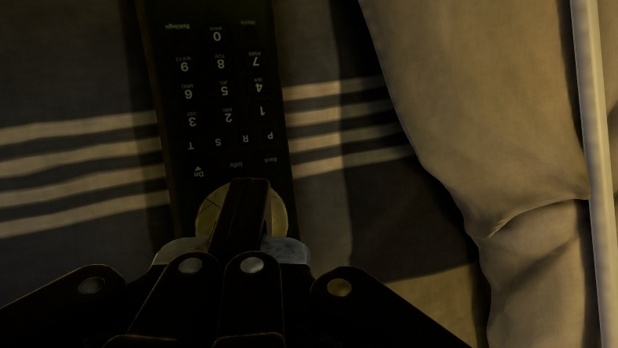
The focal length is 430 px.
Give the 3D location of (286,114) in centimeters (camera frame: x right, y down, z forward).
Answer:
(-0.9, -2.4, 17.1)

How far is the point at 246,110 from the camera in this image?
0.156 m

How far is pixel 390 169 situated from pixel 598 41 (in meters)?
0.089

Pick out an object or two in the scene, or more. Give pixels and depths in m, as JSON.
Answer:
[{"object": "white clothes hanger", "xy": [583, 35], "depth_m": 0.133}]

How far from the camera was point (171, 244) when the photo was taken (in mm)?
105

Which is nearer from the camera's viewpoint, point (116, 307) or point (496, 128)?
point (116, 307)

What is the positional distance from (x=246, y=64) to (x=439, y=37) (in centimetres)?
6.8

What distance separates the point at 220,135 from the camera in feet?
0.503

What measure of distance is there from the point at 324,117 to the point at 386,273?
80mm

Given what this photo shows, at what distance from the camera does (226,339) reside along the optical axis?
6.9cm

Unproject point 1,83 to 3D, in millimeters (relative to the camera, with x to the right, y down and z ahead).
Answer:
(-110, -33, 153)

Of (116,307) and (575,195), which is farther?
(575,195)

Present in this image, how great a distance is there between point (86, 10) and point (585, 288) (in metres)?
0.213

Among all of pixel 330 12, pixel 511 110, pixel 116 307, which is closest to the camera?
pixel 116 307

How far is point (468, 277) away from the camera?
0.205 m

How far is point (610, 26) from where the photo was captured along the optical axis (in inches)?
5.56

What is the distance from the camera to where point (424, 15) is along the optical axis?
13.9 cm

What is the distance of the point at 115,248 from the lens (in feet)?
0.541
